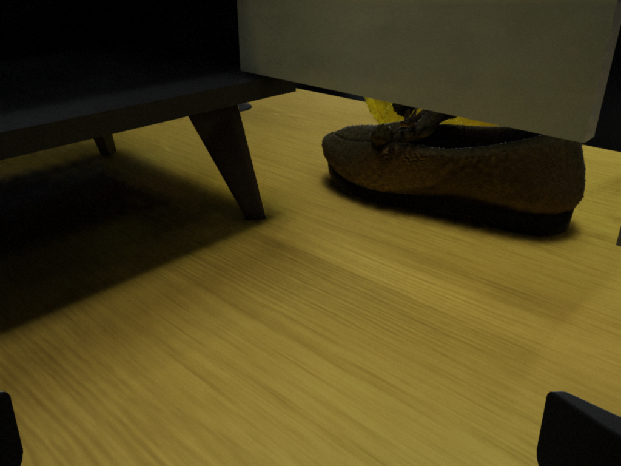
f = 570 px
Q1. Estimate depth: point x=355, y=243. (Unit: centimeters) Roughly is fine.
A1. 46

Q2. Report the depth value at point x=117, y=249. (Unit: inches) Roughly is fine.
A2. 18

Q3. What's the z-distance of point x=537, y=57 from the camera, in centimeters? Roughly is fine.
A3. 29

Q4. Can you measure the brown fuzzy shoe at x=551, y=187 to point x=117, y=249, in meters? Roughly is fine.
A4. 0.35

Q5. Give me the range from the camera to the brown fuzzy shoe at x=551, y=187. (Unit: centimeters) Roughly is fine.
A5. 44

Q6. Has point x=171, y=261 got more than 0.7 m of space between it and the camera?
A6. No.

